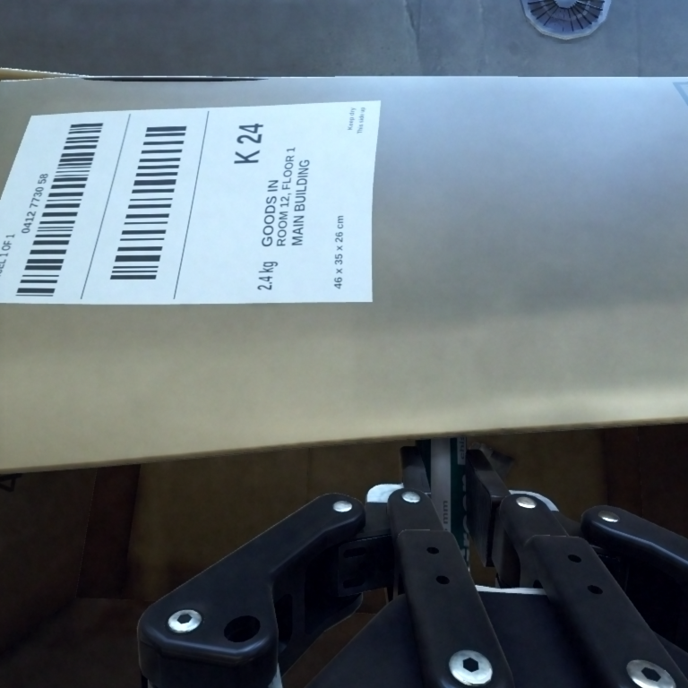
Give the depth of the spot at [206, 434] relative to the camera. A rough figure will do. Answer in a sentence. Along the camera's viewing axis, the spot at [206, 434] is 16 cm out.
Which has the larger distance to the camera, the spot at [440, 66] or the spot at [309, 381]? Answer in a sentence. Between the spot at [440, 66] and the spot at [309, 381], the more distant from the lens is the spot at [440, 66].
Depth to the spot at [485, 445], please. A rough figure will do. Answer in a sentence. The photo places the spot at [485, 445] at a depth of 44 cm.
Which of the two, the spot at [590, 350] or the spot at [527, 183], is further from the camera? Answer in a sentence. Ranking the spot at [590, 350] and the spot at [527, 183] by depth, the farther comes out as the spot at [527, 183].
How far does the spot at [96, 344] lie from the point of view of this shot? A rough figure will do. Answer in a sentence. The distance between the lens and the spot at [96, 344] is 17 cm.
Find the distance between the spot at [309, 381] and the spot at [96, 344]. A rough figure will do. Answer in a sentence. As the crow flies, the spot at [309, 381] to the spot at [96, 344] is 8 cm.
